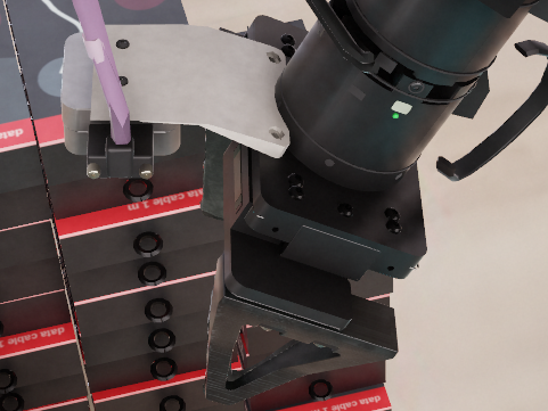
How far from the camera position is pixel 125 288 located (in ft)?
2.90

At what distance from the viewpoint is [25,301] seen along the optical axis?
35.04 inches

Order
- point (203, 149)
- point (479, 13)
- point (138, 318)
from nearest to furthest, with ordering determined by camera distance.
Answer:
point (479, 13) → point (203, 149) → point (138, 318)

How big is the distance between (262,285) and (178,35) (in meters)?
0.10

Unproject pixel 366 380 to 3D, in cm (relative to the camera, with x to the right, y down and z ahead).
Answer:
(5.0, 9.5, 103.9)

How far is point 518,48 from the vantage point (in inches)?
25.61

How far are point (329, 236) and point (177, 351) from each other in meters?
0.30

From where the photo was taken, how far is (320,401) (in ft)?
3.41

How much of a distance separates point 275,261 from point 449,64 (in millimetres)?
91

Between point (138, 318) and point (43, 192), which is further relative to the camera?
point (138, 318)

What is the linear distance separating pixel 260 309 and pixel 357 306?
0.04 meters

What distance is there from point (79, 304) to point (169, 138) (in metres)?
0.23

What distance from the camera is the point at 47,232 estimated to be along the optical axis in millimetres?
852

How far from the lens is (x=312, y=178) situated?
2.170 feet

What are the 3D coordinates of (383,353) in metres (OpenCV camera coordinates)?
(0.038, 0.051, 0.664)

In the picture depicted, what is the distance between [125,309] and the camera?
0.90m

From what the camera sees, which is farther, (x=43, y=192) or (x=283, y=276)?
(x=43, y=192)

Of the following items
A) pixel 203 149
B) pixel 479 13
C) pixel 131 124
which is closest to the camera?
pixel 479 13

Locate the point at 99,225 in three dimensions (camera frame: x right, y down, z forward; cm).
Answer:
(-7.7, 0.9, 84.0)

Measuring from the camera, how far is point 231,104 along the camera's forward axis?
0.66m

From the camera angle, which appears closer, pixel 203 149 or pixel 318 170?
pixel 318 170

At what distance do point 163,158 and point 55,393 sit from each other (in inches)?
6.79

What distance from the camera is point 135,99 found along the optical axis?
65.8 cm
